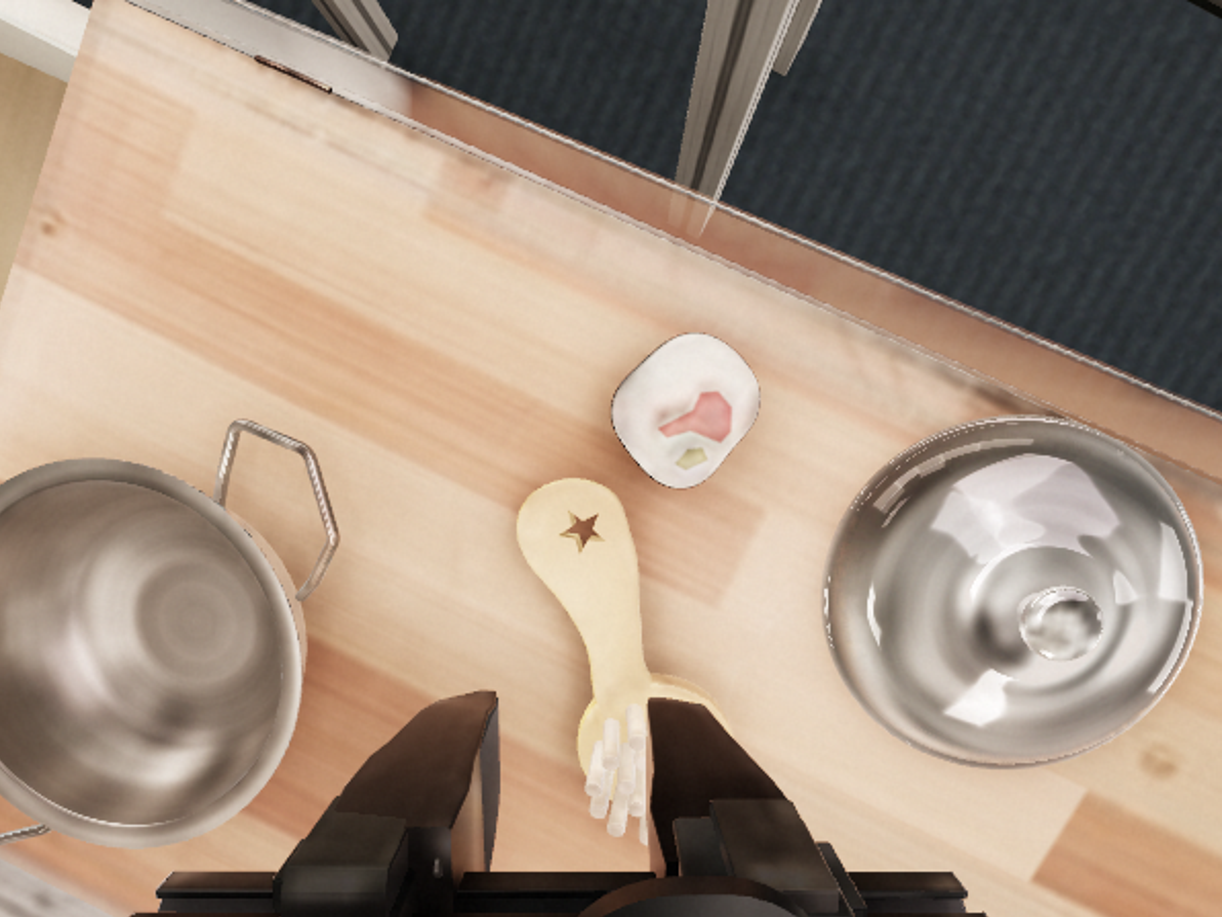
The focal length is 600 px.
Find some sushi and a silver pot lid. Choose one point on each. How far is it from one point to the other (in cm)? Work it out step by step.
Sushi: at (708, 403), depth ≈ 13.4 cm
Silver pot lid: at (1058, 569), depth ≈ 14.0 cm
Gap in the image plane ≈ 9.0 cm
Depth gap = 14.0 − 13.4 = 0.6 cm
Straight-line distance = √(gap in the image plane² + depth gap²) = √(9.0² + 0.6²) = 9.0 cm
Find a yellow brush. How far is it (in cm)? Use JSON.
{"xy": [607, 593], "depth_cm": 15.3}
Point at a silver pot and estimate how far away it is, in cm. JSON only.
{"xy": [191, 673], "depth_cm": 17.3}
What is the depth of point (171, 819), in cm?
14.7
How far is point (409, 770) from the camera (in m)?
0.082
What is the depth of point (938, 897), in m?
0.073
